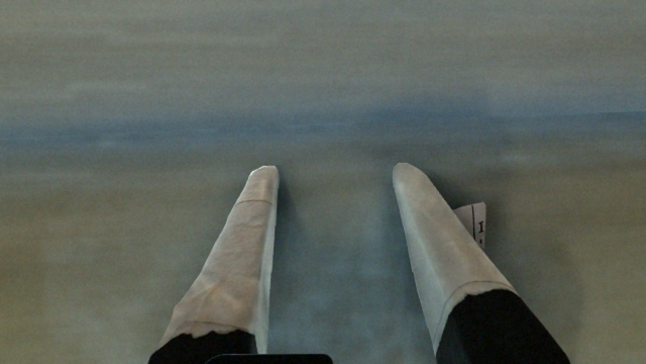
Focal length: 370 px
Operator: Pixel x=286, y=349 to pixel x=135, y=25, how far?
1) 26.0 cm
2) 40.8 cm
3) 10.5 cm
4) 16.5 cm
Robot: 4
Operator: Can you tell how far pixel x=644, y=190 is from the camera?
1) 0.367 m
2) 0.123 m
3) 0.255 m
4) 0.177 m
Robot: 2
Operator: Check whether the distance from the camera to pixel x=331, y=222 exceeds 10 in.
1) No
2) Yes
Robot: 1
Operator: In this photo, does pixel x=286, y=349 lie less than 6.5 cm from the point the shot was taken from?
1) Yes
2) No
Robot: 2
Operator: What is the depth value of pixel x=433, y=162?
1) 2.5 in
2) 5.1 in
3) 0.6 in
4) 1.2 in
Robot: 2
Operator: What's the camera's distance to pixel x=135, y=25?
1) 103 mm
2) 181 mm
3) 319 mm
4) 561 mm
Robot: 2
